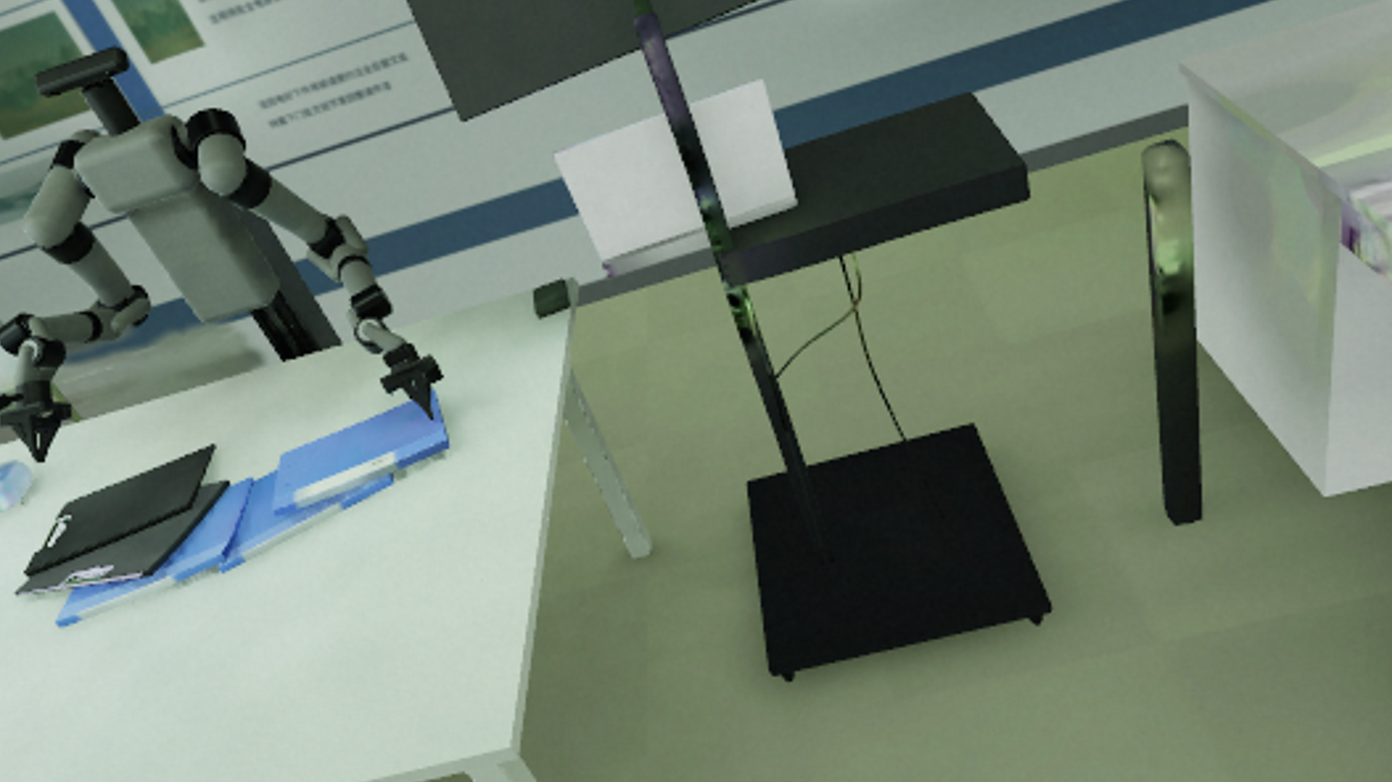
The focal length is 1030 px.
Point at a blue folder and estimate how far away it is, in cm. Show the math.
Pixel: (331, 463)
Edge pixels: (274, 489), (443, 418)
Size in the image = √((443 - 274)² + (489 - 418)²) = 183 px
True size ≈ 30.9 cm
Depth = focal length · true size / size in the image = 1030 · 30.9 / 183 = 173.9 cm
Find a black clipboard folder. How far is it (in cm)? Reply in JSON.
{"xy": [91, 516], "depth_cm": 195.7}
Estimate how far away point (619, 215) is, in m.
1.797
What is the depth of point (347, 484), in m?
1.745
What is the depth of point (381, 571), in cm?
158.4
